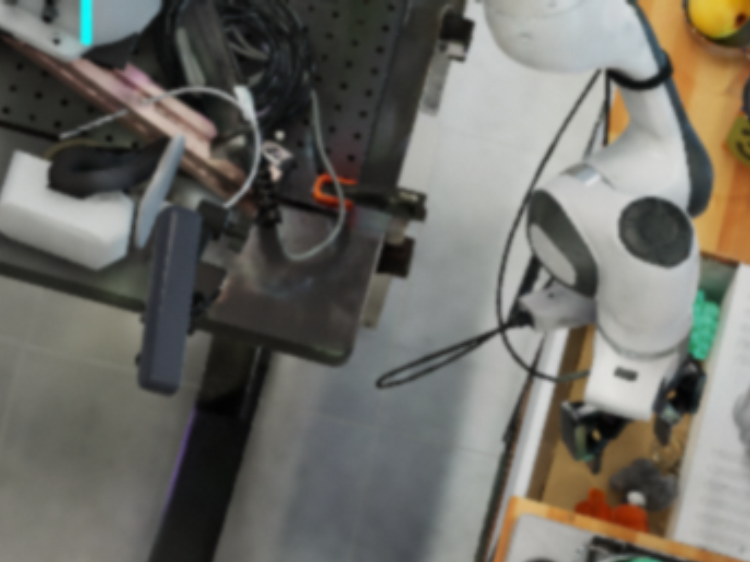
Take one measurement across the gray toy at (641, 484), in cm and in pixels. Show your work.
Actual span ≈ 6.1 cm
Edges: (625, 468), (666, 509)
Apparent span = √((666 - 625)² + (509 - 468)²) = 58 px
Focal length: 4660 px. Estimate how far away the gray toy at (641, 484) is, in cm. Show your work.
Distance = focal length · actual span / apparent span = 4660 · 6.1 / 58 = 490.1 cm
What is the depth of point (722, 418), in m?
4.61
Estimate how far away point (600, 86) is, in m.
5.44
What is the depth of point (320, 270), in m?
4.45
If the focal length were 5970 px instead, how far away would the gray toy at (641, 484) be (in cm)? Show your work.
Distance = focal length · actual span / apparent span = 5970 · 6.1 / 58 = 627.9 cm
